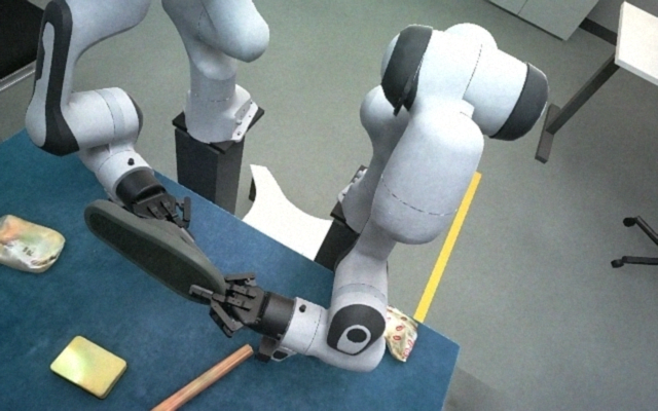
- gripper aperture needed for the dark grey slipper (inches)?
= 4.0
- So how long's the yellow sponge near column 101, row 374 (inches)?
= 4.4
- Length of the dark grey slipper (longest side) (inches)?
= 10.4
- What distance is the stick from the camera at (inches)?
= 31.5
